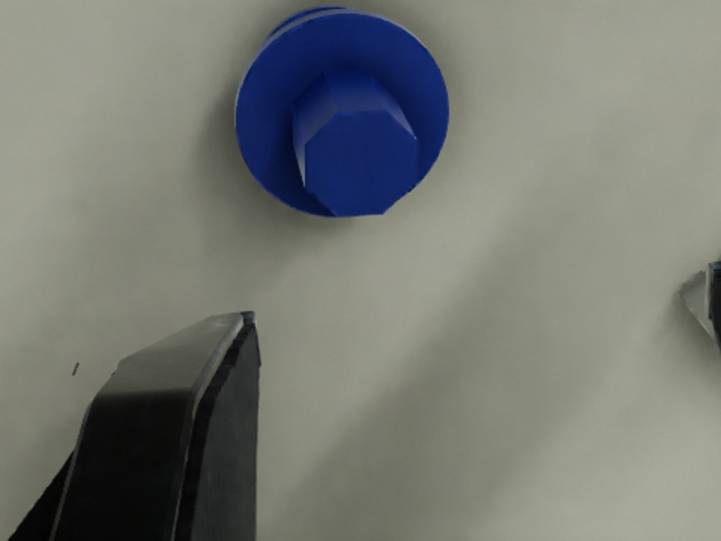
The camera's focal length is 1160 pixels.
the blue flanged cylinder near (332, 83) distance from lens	11.7 centimetres.
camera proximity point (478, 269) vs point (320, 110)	Point (320, 110).
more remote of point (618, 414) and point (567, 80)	Point (618, 414).
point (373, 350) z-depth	15.6 centimetres.
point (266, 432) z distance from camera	16.0 centimetres.
